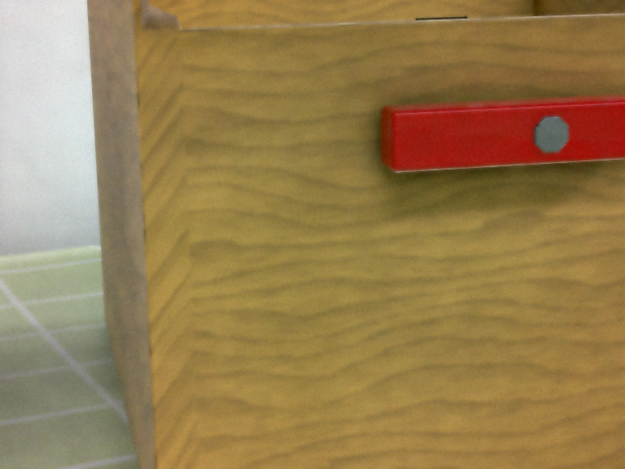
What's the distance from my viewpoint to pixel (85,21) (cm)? 53.7 centimetres
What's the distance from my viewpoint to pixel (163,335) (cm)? 26.1 centimetres
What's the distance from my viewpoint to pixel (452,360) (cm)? 27.6 centimetres
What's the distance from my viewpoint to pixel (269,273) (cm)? 26.3 centimetres
